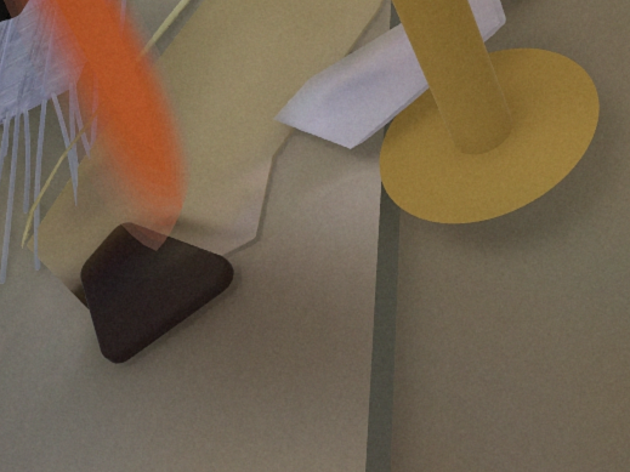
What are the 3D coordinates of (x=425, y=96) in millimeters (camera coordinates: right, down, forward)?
(43, -54, 326)

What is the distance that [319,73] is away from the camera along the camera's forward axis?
0.35m

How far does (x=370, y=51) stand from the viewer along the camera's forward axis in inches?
13.46

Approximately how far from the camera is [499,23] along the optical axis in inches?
12.14

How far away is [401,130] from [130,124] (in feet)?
0.40

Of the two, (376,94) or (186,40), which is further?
(186,40)

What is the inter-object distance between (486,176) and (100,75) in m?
0.13

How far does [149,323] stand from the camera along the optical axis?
1.035ft

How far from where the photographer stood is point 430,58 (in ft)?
0.90

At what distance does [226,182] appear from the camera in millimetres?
352

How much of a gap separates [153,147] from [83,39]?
3.9 centimetres

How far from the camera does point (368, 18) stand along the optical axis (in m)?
0.37

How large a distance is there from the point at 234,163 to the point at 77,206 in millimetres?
89

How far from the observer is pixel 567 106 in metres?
0.29

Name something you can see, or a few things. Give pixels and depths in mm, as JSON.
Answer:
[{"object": "flat white strip", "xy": [375, 77], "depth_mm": 325}, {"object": "orange fan blades", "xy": [113, 67], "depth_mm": 237}, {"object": "yellow stand", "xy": [461, 146], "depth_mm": 297}, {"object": "dark brown block", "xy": [138, 294], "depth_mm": 328}]

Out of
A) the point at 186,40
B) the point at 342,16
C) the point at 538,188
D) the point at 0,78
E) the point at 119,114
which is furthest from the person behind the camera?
the point at 0,78

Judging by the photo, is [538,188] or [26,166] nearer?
[538,188]

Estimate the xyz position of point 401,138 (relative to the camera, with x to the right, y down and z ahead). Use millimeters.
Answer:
(33, -37, 319)
